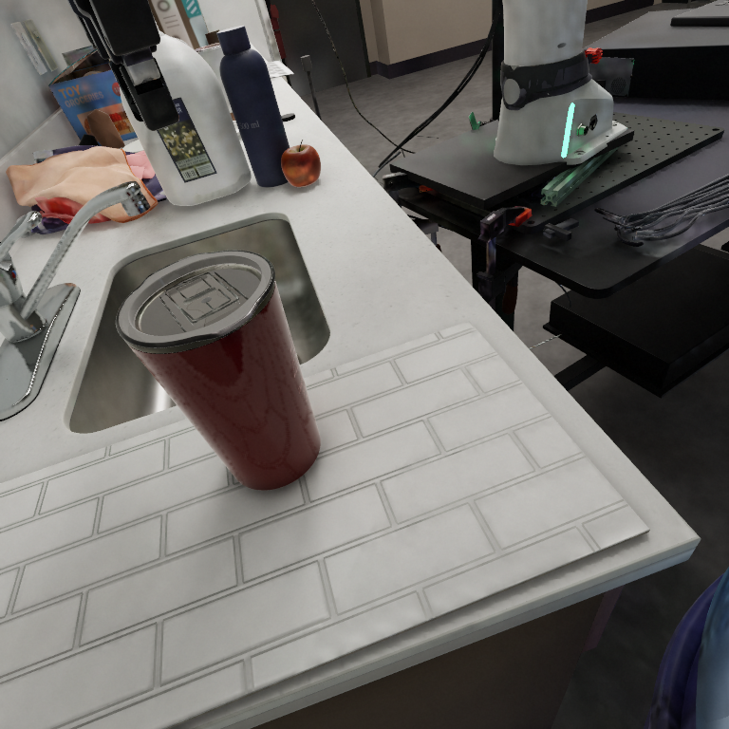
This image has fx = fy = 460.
depth offset the dark blue bottle at (247,77) relative to the dark red tumbler at (239,372) (inches): 17.1
depth offset the surface at (421,704) relative to the surface at (174,394) (inches): 4.0
depth offset the surface at (608,664) relative to the surface at (118,711) (inches): 27.2
depth offset the surface at (345,510) relative to the surface at (298,607) (inches): 1.6
the surface at (417,499) z-depth (inches): 11.7
straight-line distance the surface at (608,664) to the dark blue bottle at (247,77) (inches): 49.3
